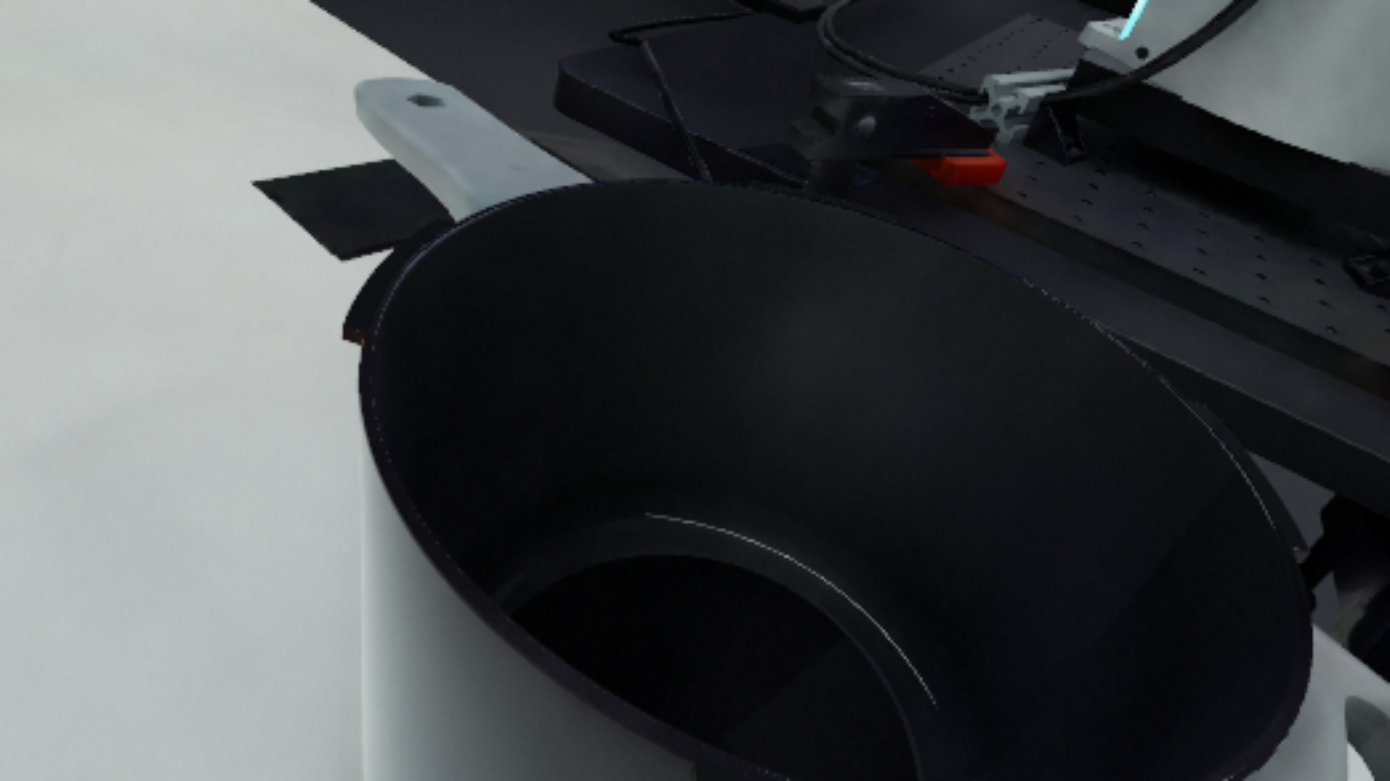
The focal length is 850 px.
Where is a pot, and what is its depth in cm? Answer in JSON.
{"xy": [710, 761], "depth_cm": 5.9}
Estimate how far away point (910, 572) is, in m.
0.174
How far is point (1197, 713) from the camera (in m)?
0.100
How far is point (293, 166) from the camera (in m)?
0.274
